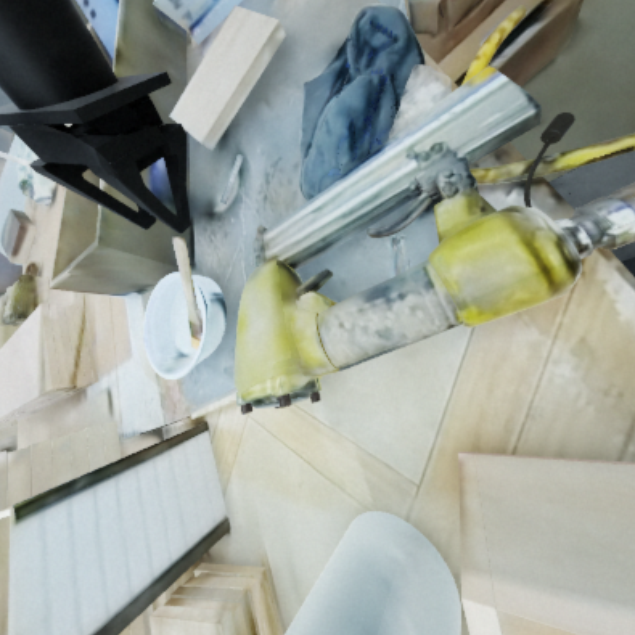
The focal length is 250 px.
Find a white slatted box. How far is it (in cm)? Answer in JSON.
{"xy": [36, 626], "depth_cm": 15.1}
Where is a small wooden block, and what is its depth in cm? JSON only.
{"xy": [253, 44], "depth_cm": 27.0}
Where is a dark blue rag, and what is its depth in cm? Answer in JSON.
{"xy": [372, 76], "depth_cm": 20.3}
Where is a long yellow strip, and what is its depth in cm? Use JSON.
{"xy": [557, 159], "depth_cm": 14.8}
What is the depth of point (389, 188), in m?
0.172
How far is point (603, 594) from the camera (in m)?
0.072
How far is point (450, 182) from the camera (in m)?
0.143
